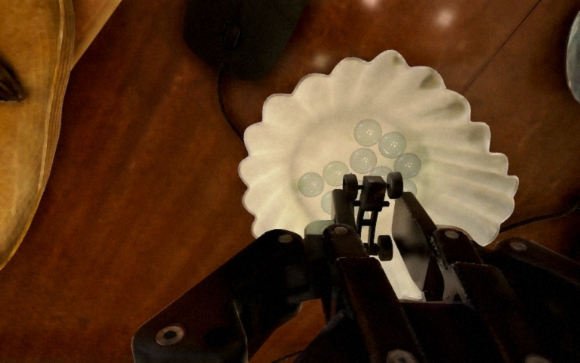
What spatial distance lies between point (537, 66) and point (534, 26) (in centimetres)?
2.4

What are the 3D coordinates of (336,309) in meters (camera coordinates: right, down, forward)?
(0.012, 0.034, 0.101)

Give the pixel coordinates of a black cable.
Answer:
(223, 108)

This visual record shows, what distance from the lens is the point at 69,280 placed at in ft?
0.998

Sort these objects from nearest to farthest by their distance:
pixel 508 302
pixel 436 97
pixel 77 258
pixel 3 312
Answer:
1. pixel 508 302
2. pixel 436 97
3. pixel 77 258
4. pixel 3 312

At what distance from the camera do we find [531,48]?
229 millimetres

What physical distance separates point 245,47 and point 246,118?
52mm

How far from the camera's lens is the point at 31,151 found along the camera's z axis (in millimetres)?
245

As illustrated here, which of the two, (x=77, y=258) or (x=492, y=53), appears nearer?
(x=492, y=53)

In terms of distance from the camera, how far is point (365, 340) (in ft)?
0.244

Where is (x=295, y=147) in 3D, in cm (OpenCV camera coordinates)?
(0.4, -2.3, 25.4)

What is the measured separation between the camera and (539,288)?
0.120 metres

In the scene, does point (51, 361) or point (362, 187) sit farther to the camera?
point (51, 361)

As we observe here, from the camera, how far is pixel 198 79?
0.792ft

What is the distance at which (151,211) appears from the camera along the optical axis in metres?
0.278

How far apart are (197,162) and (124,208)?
0.222 ft

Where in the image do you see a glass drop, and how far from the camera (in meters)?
[362,163], 0.245 meters

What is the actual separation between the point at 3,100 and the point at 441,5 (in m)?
0.265

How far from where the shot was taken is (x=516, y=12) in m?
0.222
